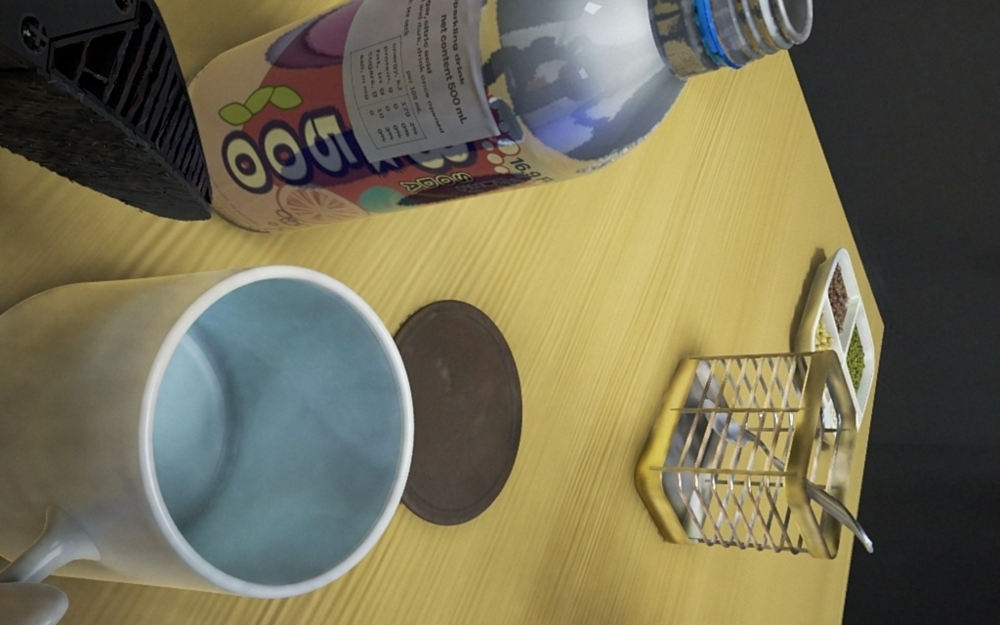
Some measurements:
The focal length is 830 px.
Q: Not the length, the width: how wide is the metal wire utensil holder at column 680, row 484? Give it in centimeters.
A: My estimate is 13.3 cm.
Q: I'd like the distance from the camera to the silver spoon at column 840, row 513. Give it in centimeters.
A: The silver spoon at column 840, row 513 sits about 41.5 cm away.
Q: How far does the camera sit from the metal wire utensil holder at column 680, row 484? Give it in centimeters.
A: The camera is 48.5 cm from the metal wire utensil holder at column 680, row 484.
